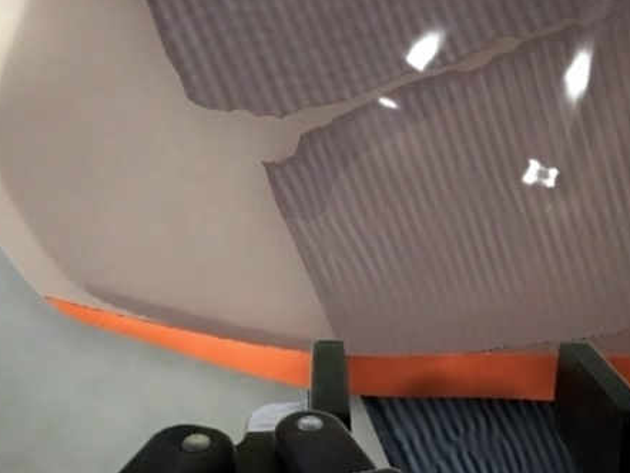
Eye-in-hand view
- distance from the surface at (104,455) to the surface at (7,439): 24 mm.
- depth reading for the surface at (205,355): 166 mm.
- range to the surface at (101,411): 180 mm.
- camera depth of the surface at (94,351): 174 mm.
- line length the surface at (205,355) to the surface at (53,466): 56 mm.
